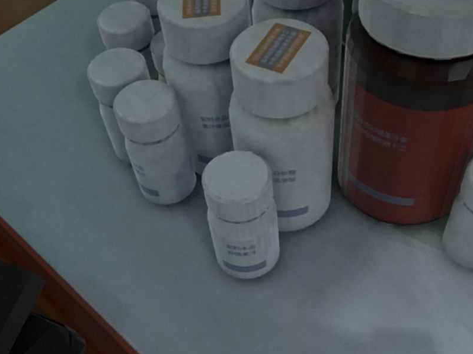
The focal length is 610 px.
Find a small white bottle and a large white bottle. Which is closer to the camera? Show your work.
Small white bottle: at (157, 175), depth ≈ 29.9 cm
Large white bottle: at (264, 58), depth ≈ 23.6 cm
Depths: 23.6 < 29.9
Closer to the camera: large white bottle
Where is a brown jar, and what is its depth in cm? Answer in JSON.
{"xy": [405, 142], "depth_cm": 25.3}
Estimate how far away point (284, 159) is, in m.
0.259
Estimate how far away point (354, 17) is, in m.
0.248
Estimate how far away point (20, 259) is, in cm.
32.0
